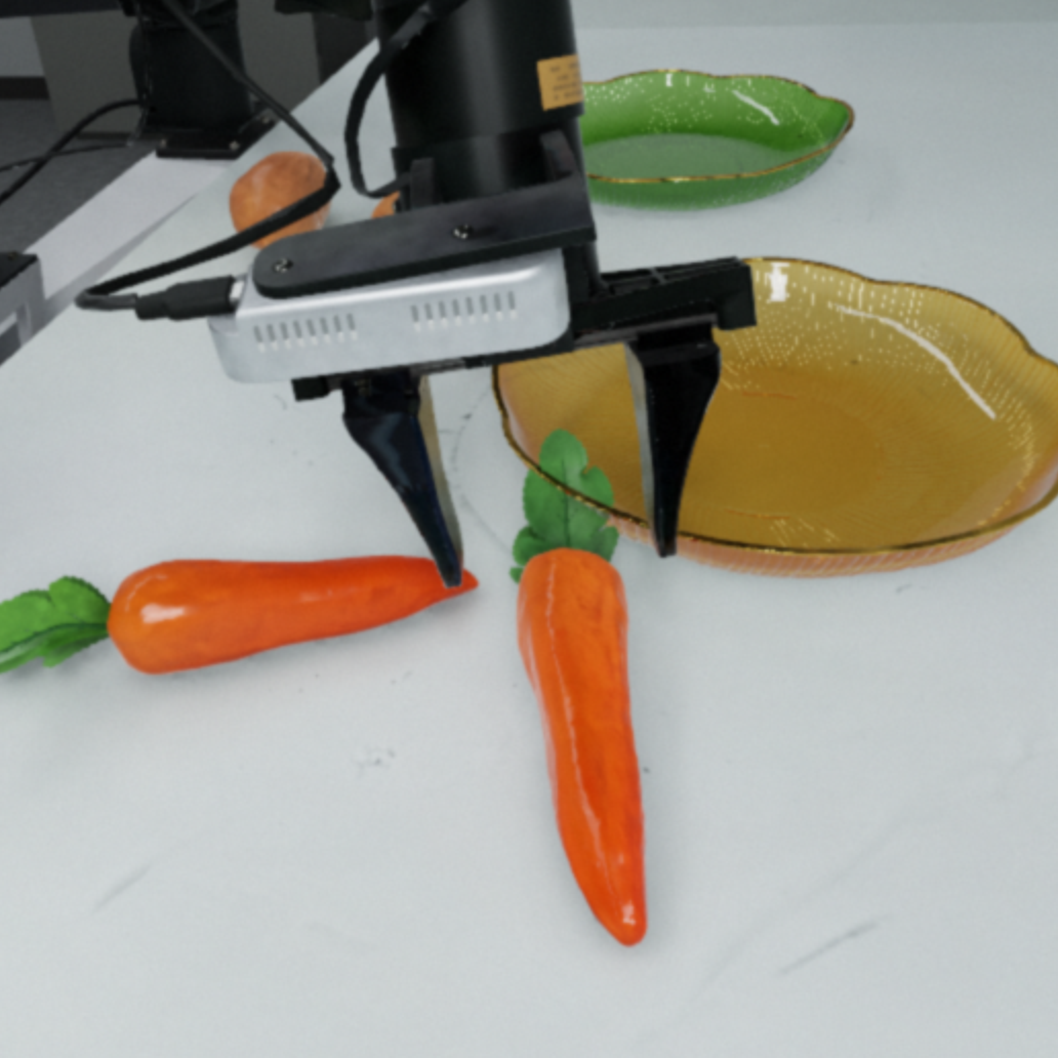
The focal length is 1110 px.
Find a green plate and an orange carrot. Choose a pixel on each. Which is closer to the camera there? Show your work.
Green plate: pixel (624, 124), depth ≈ 89.5 cm
Orange carrot: pixel (575, 632), depth ≈ 37.7 cm
Compare the depths: 37.7 < 89.5
Closer: orange carrot
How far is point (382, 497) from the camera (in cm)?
50.7
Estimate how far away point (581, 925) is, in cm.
32.1
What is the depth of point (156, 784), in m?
0.378
